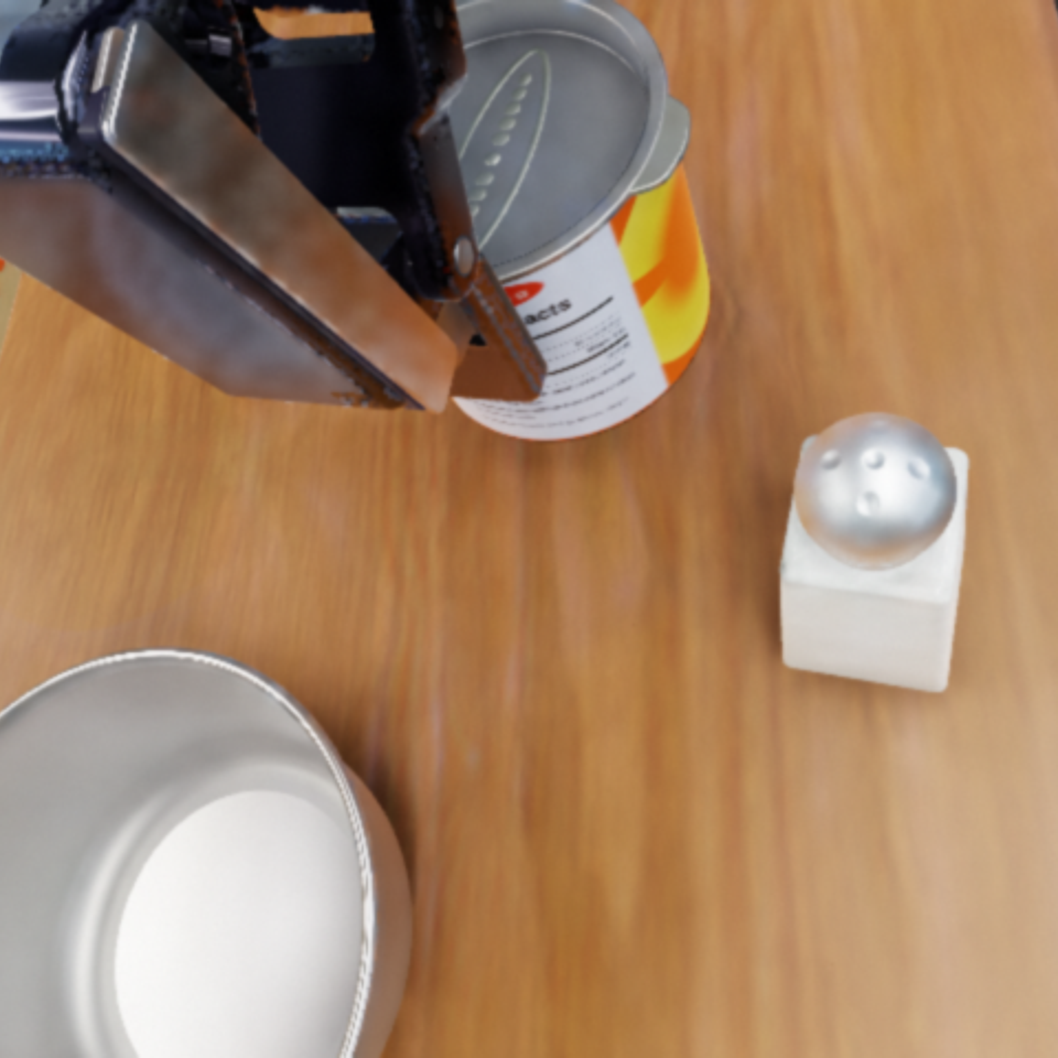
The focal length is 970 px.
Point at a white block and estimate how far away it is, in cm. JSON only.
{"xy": [891, 571], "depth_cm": 16.7}
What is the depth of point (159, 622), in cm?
27.5
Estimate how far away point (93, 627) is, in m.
0.281
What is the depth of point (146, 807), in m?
0.251
